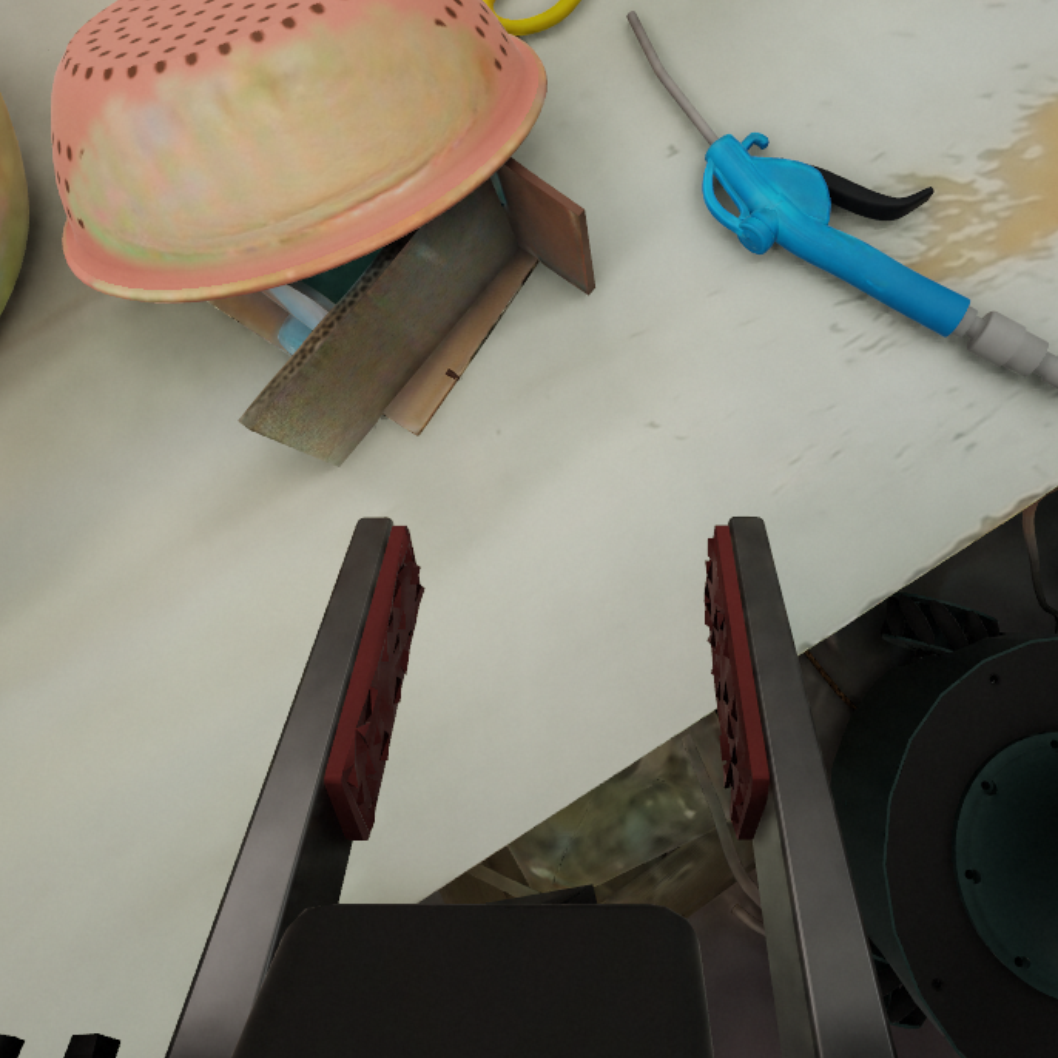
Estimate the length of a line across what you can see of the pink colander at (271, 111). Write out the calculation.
True size ~ 18.8 cm
Endpoints: (58, 189), (504, 27)
Apparent size = sqrt((504 - 58)**2 + (189 - 27)**2) = 475 px
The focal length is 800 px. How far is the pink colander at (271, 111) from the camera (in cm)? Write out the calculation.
Depth = focal length * true size / apparent size = 800 * 18.8 / 475 = 31.7 cm
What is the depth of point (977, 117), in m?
0.439
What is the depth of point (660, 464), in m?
0.391
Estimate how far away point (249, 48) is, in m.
0.279
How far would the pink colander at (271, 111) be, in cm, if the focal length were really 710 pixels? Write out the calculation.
Depth = focal length * true size / apparent size = 710 * 18.8 / 475 = 28.1 cm
